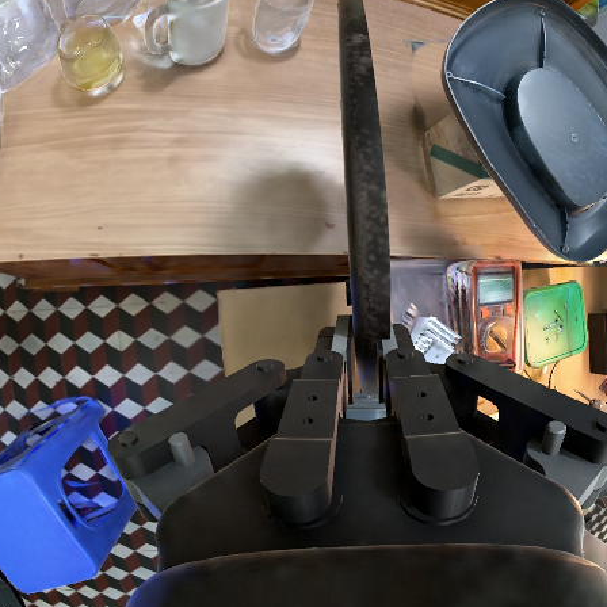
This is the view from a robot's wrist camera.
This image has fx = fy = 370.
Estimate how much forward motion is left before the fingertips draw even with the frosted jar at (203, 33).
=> around 24.1 cm
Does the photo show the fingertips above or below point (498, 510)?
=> above
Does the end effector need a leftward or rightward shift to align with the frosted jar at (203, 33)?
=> left
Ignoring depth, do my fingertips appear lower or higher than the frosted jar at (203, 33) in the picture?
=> lower
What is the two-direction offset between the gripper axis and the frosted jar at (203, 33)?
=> left by 17.0 cm, then up by 24.1 cm
